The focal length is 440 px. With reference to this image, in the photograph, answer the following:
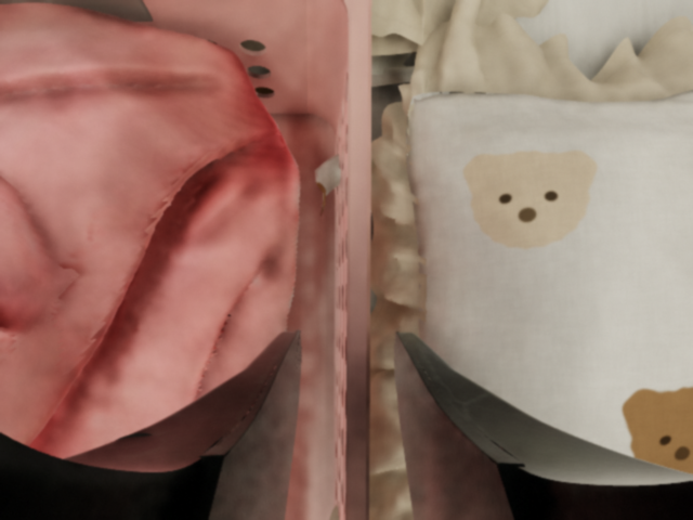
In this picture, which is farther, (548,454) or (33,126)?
(33,126)

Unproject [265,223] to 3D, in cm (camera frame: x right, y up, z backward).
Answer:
(-2.6, 1.2, -14.0)

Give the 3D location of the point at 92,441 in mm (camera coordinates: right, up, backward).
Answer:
(-79, -56, -137)

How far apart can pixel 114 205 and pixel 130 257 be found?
1.4 cm

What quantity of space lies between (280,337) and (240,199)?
4.6 cm

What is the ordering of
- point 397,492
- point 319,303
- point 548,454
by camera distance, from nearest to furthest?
point 548,454 < point 397,492 < point 319,303

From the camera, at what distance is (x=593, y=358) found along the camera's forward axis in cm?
12.4

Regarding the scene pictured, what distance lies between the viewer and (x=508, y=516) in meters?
0.045

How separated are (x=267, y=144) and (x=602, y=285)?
108 millimetres

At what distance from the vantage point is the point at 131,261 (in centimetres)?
11.6

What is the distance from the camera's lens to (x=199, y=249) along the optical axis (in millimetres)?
138

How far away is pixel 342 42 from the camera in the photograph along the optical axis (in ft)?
0.437

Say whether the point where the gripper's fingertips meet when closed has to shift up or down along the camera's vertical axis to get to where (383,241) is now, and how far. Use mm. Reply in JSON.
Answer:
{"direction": "up", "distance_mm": 27}

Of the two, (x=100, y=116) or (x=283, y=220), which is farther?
(x=283, y=220)

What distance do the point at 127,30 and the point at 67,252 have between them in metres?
0.066

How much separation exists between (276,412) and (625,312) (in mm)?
100

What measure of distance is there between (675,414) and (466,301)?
6.5 centimetres

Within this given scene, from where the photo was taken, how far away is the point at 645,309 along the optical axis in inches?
4.88

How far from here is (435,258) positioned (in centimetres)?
14.7

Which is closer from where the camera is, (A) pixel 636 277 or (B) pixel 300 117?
(A) pixel 636 277

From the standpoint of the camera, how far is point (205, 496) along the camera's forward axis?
46 millimetres

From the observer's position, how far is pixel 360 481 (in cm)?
11.1

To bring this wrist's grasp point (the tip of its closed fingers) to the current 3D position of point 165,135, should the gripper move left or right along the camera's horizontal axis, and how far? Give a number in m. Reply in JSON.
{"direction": "left", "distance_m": 0.051}

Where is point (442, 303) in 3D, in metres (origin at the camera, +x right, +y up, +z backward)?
(0.031, -0.014, -0.145)

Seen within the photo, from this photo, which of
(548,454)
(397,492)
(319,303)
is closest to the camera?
(548,454)

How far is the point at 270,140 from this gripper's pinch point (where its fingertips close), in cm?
6.4

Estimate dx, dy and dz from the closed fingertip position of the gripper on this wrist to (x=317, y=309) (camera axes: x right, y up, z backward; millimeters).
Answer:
(-14, -2, -65)
